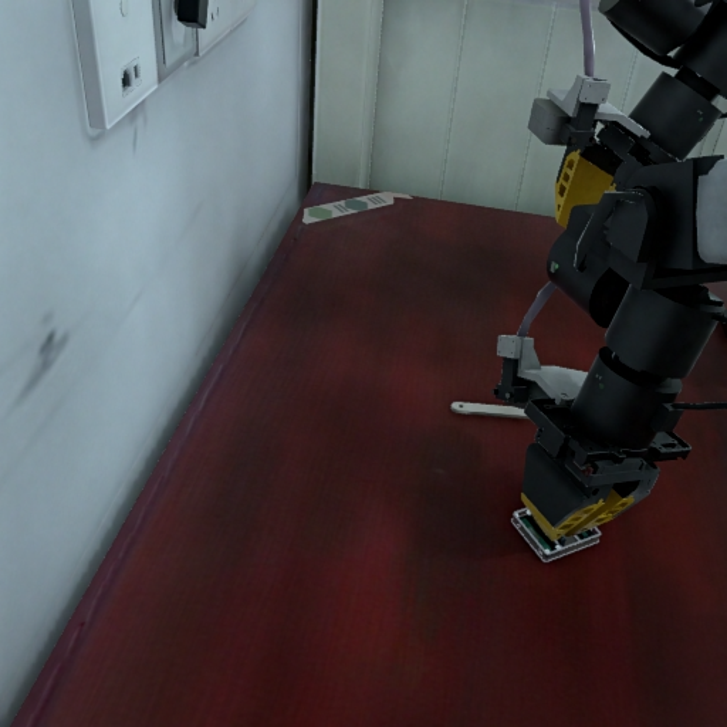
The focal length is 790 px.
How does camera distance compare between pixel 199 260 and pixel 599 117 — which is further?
pixel 199 260

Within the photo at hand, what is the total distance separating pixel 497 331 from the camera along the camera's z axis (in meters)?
0.806

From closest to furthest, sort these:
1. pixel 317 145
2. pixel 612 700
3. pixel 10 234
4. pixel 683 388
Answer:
pixel 10 234, pixel 612 700, pixel 683 388, pixel 317 145

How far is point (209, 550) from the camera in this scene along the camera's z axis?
55.8 cm

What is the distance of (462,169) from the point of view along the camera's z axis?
3.468 feet

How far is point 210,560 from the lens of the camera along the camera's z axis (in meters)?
0.551

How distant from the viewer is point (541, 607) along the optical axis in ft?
1.767

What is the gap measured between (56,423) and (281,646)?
19.7 cm

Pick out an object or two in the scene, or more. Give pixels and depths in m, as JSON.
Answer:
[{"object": "white strip", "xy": [367, 200], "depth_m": 1.026}, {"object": "clear cartridge pack", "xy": [561, 551], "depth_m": 0.570}]

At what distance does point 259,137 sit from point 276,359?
277mm

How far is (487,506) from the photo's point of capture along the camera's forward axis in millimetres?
610

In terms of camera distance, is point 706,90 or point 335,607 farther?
point 706,90

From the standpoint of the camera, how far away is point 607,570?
1.864 feet

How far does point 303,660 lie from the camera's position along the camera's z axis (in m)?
0.494

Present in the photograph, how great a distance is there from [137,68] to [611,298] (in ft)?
1.110

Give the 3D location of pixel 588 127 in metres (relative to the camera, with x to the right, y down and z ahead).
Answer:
(0.167, -0.176, 0.588)

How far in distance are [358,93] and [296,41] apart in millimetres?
99

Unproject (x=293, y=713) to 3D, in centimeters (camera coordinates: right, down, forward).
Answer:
(-4.1, 20.6, 46.6)
